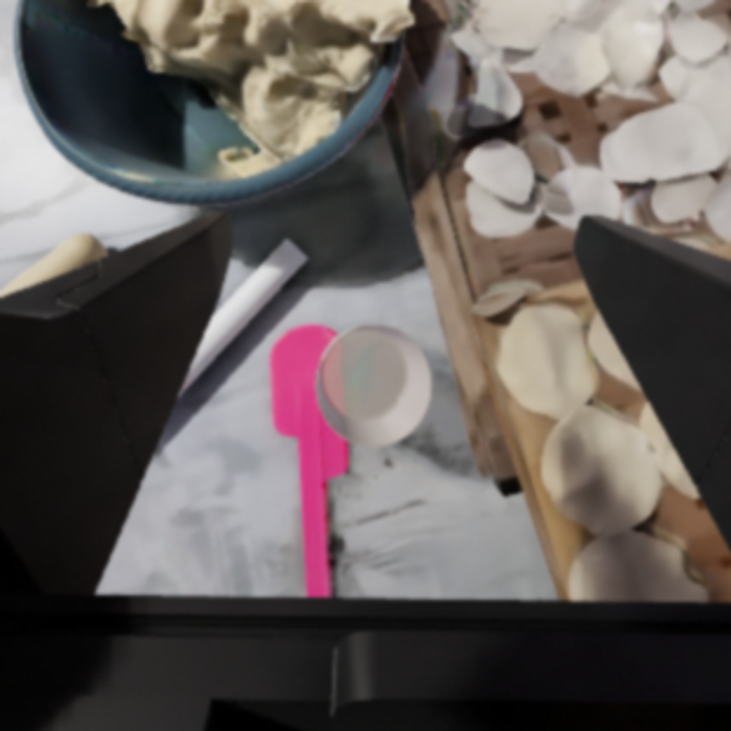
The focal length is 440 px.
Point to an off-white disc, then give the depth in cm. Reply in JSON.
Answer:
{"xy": [659, 144], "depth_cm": 25.1}

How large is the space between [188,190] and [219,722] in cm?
22.2

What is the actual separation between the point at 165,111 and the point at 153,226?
8.7 centimetres

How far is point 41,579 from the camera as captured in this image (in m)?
0.068

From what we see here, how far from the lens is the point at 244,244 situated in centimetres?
30.2

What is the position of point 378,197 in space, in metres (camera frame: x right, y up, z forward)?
(0.009, 0.131, 0.299)

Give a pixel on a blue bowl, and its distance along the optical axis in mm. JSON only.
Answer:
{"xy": [57, 31], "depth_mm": 216}

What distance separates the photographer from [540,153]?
263 millimetres

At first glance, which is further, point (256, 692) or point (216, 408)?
point (216, 408)

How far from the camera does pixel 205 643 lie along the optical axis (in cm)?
4.7

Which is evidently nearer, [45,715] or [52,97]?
[45,715]

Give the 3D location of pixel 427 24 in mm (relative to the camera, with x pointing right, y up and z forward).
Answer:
(45, 249, 252)

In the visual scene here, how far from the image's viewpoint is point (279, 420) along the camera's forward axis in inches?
12.41

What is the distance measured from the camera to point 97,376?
6.7 cm

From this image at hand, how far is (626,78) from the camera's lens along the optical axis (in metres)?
0.249

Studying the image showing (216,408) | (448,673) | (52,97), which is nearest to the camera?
(448,673)

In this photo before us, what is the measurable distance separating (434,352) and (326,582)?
15.1cm

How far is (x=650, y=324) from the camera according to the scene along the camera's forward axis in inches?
3.41

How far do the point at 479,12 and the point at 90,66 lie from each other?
263mm
